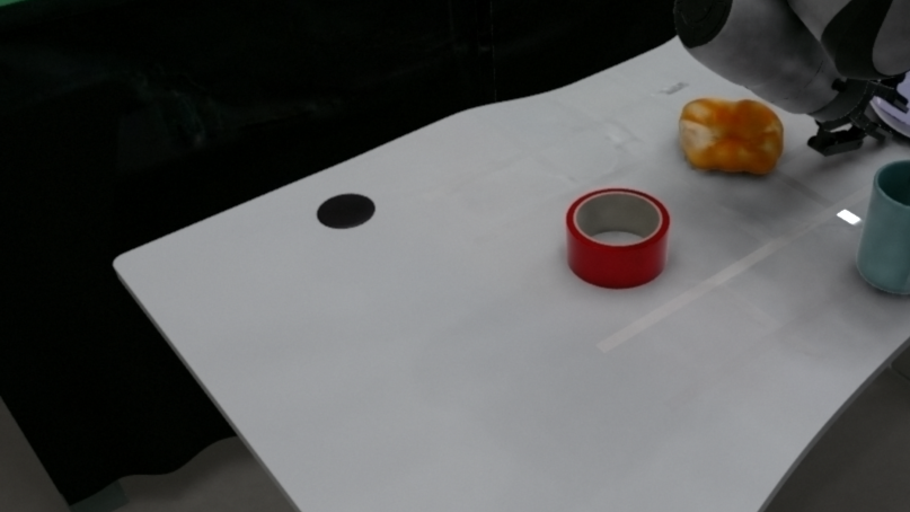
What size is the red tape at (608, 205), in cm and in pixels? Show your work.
Physical size ≈ 9.3 cm
Edges: (566, 239), (668, 239)
Size in the image = 668 - 566 = 102 px
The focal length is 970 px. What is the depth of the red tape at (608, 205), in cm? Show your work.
Distance = focal length · physical size / size in the image = 970 · 9.3 / 102 = 88.4 cm
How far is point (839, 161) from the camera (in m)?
1.030
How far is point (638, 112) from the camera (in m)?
1.105
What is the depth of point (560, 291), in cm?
88.0
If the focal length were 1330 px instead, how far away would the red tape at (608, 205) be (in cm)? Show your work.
Distance = focal length · physical size / size in the image = 1330 · 9.3 / 102 = 121.3 cm
